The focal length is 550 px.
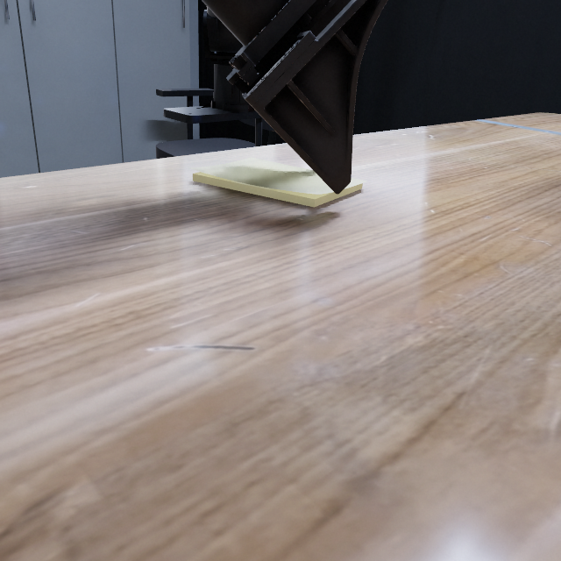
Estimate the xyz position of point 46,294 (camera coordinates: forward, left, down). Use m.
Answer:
(0.231, 0.098, 0.006)

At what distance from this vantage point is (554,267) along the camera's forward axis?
287mm

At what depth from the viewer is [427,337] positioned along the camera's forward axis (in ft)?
0.702

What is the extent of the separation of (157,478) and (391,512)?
0.059 meters

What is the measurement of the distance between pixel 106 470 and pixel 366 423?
7.4cm

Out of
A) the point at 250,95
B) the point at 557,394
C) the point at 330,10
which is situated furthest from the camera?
the point at 330,10

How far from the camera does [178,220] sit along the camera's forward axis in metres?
0.325

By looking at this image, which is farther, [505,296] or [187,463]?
[505,296]

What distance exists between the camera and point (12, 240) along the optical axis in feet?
0.930

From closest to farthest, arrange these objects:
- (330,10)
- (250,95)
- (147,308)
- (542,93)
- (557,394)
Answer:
1. (557,394)
2. (147,308)
3. (250,95)
4. (330,10)
5. (542,93)

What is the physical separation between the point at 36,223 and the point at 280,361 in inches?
7.37

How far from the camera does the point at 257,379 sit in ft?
0.599

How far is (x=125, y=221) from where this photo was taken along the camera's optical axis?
12.57 inches

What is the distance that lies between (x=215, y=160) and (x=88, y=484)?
367mm

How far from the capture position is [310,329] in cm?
21.5

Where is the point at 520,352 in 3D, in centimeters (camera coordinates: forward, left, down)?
(20.7, -9.0, 2.7)

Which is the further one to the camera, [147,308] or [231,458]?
[147,308]

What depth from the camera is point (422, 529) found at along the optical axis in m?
0.131

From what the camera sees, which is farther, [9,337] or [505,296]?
[505,296]

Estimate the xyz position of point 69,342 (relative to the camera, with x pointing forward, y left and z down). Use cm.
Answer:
(19.8, 7.5, 2.2)

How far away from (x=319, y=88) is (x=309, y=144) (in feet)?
0.107

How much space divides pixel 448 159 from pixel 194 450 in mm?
451

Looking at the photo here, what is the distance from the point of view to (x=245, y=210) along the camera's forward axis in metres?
0.349
